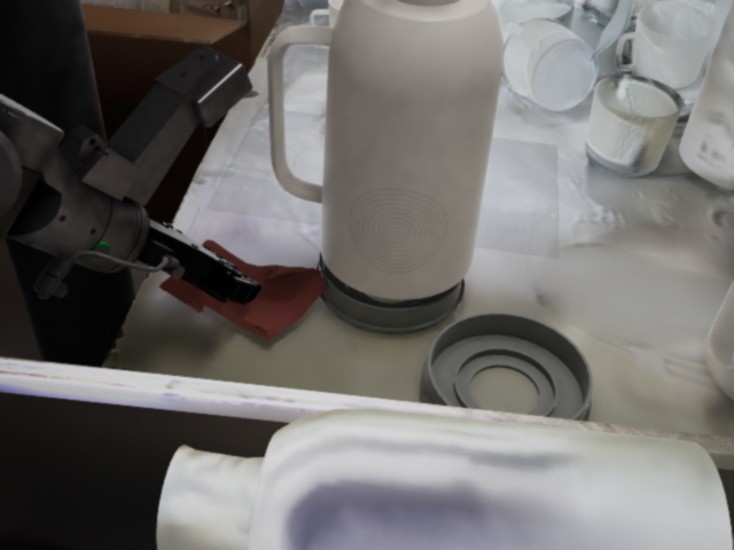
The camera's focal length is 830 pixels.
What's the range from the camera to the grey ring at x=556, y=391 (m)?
0.64 m

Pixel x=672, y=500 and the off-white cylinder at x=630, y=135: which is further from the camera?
The off-white cylinder at x=630, y=135

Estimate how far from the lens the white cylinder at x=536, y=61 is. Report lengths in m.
0.90 m

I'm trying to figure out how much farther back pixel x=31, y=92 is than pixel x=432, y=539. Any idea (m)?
0.40 m

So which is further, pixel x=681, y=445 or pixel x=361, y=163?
Pixel x=361, y=163

